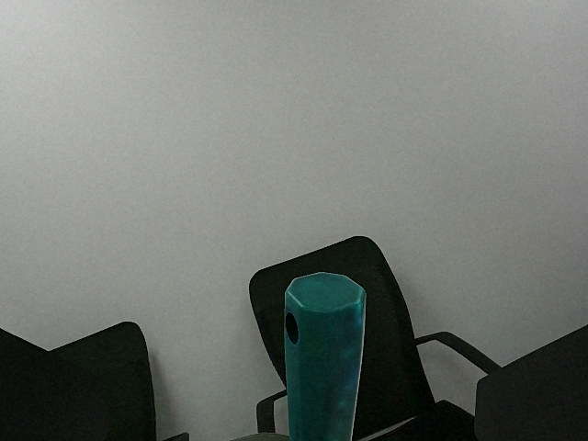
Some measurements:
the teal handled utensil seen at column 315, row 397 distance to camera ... 10.4 cm
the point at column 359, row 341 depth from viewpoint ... 10.2 cm
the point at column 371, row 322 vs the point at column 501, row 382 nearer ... the point at column 501, row 382
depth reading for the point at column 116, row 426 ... 98.6 cm
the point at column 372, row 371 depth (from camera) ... 109.1 cm
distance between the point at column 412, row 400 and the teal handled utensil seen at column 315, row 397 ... 117.3 cm
